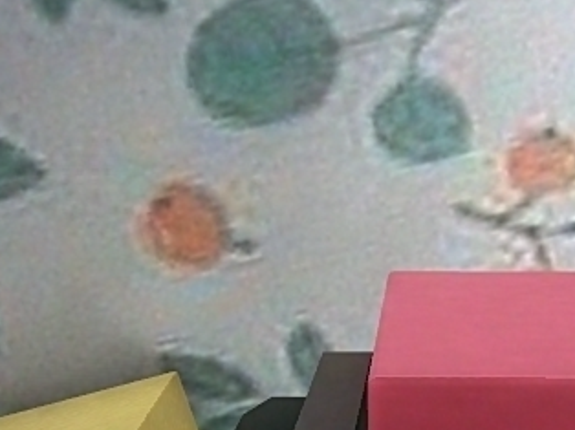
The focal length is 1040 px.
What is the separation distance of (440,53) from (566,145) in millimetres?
37

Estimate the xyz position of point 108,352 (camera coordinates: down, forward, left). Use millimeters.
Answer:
(34, 267, 44)

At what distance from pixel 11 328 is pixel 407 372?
0.21 m

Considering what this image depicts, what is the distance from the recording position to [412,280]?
0.347 feet

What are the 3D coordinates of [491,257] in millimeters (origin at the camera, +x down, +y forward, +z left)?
(10, 250, -49)

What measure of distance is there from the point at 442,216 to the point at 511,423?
0.575 ft

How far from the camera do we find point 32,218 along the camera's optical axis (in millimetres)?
262

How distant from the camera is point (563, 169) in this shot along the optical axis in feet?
0.80

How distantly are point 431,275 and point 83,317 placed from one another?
17.2 cm

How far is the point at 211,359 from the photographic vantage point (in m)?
0.26

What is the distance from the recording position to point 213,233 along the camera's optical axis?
0.838ft

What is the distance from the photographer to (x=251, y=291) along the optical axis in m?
0.26

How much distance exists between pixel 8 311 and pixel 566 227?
0.454ft

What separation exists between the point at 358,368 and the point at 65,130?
170mm

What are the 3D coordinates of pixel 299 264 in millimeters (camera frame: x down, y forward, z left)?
(12, 255, -3)

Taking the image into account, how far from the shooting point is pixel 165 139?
253 mm

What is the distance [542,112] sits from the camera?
0.24m

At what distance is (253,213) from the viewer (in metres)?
0.25
